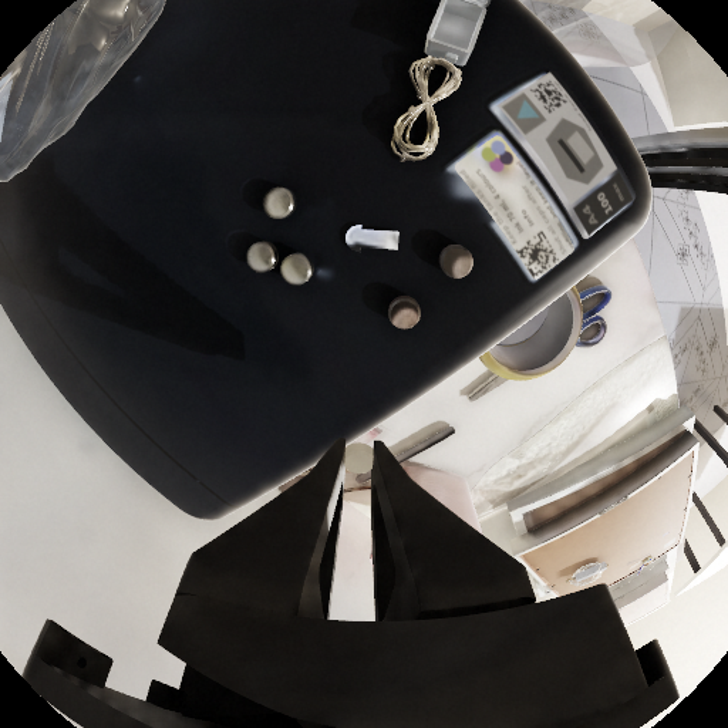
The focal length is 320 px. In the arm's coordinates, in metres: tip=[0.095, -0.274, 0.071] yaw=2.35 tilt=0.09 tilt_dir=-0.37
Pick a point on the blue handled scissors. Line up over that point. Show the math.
Blue handled scissors: pixel (590, 320)
Where the gripper would land: (366, 408)
Error right in the image ≈ 0.211 m
Error up in the image ≈ 0.012 m
Image right, in the arm's axes = (cos(yaw), sin(yaw)) = (cos(2.35), sin(2.35)) = (-0.703, 0.711)
Image up, in the arm's axes = (-sin(yaw), cos(yaw)) = (-0.711, -0.703)
Move = error right × image right + error up × image up = 0.211 × (-0.703, 0.711) + 0.012 × (-0.711, -0.703) = (-0.157, 0.142) m
New position = tip + move = (0.095, -0.274) + (-0.157, 0.142) = (-0.062, -0.132) m
Length of the move = √((-0.157)² + 0.142²) = 0.212 m
Lined up to begin with (within 0.02 m)? 0.212 ≥ 0.02, so no
